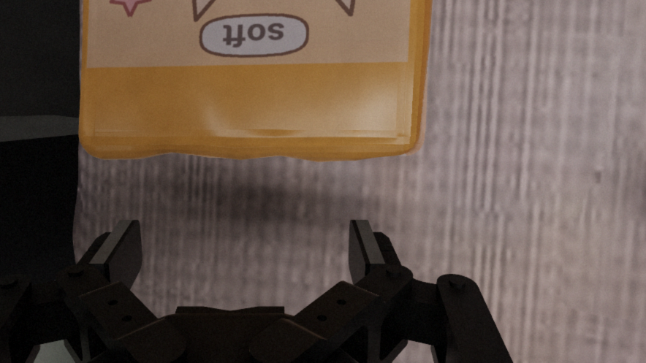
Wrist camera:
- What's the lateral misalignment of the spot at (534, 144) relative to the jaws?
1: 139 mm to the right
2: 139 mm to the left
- 1: 139 mm to the right
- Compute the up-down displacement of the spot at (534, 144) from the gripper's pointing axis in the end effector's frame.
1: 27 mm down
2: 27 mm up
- 2: 27 mm up
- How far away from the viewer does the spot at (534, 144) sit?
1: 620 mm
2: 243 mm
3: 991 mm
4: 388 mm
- 2: 243 mm
